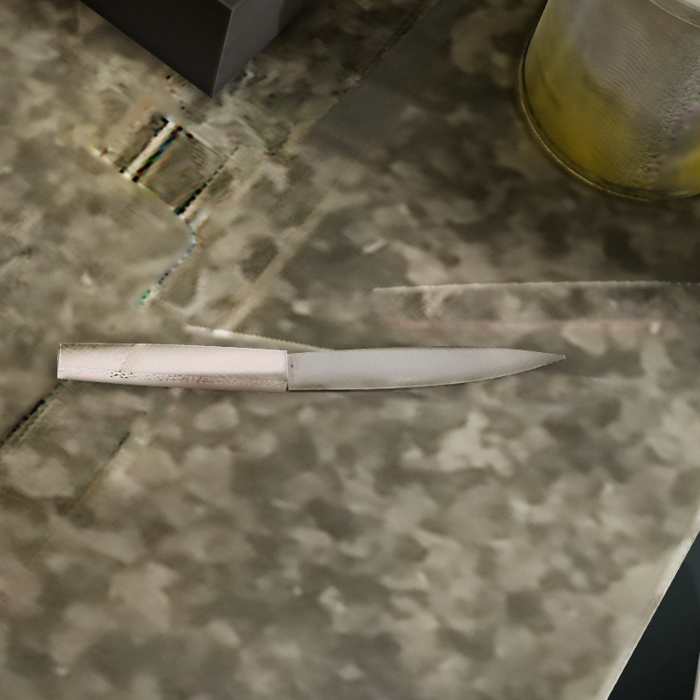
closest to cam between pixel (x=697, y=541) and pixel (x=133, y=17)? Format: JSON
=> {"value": "pixel (x=133, y=17)"}
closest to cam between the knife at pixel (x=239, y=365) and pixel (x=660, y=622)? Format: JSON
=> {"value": "knife at pixel (x=239, y=365)"}
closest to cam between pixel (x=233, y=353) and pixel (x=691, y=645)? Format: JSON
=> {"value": "pixel (x=233, y=353)"}
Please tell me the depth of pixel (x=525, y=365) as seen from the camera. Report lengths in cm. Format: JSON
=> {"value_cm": 77.9}
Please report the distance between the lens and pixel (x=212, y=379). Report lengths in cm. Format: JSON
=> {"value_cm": 74.5}
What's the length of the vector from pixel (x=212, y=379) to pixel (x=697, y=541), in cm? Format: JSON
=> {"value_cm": 43.7}
